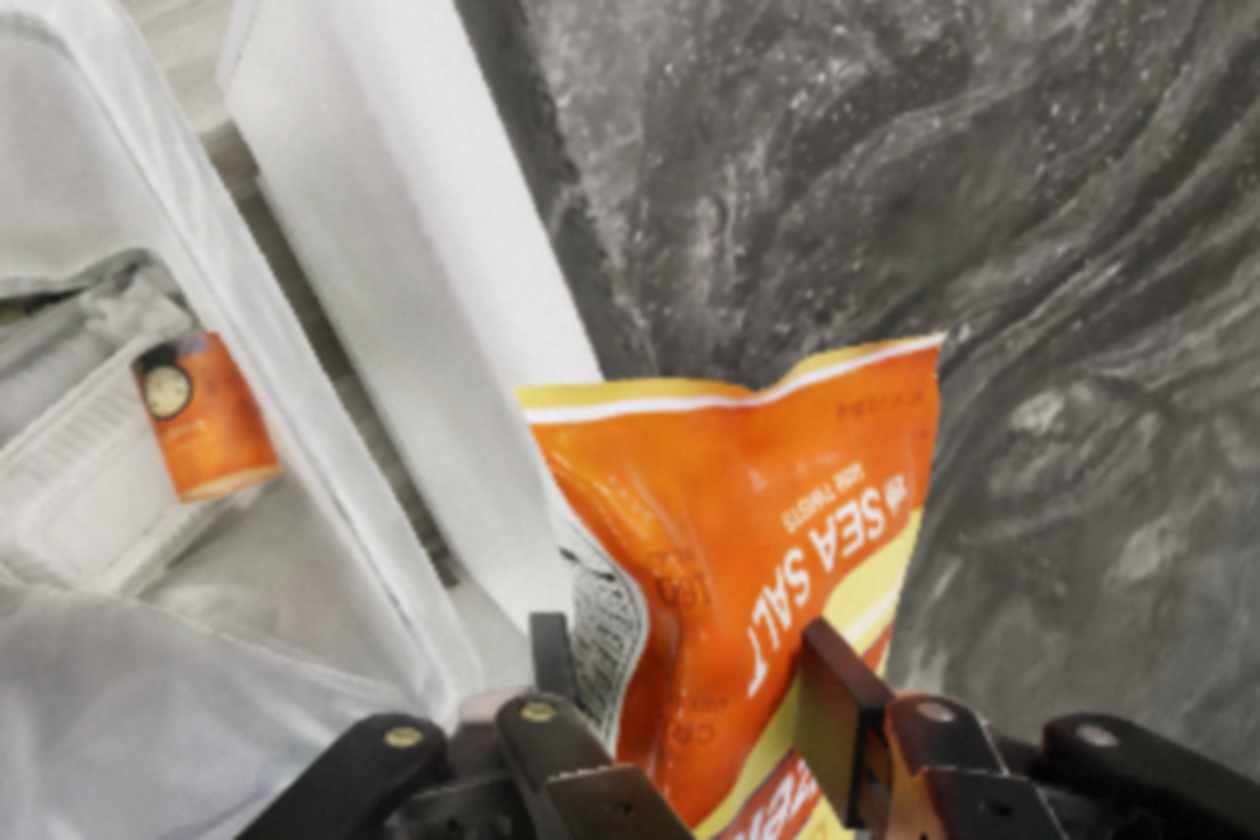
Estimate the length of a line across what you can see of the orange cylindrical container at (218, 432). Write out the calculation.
True span ≈ 12.2 cm
Edges: (177, 339), (233, 492)
Span in pixels = √((233 − 177)² + (492 − 339)²) = 163 px
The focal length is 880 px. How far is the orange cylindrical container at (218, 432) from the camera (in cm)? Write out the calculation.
Depth = focal length × true span ÷ span in pixels = 880 × 12.2 ÷ 163 = 65.9 cm
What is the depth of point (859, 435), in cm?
17.4
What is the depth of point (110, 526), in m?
0.676
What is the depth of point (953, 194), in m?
0.259
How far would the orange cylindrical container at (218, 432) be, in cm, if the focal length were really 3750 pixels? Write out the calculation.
Depth = focal length × true span ÷ span in pixels = 3750 × 12.2 ÷ 163 = 280.7 cm
